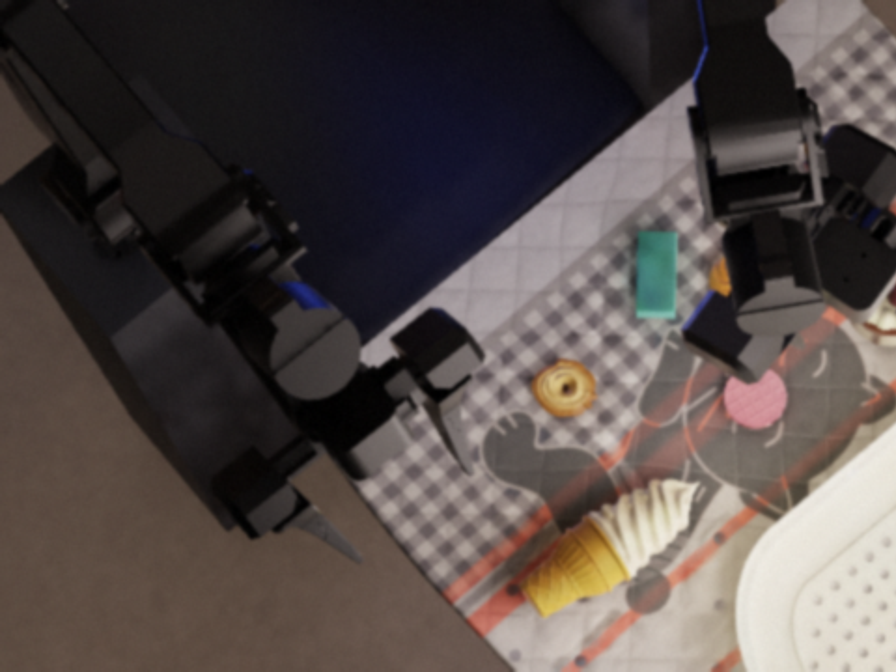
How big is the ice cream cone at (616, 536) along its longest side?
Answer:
0.5 feet
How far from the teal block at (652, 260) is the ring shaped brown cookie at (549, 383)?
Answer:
0.4 feet
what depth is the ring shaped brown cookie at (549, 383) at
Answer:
9.4 feet
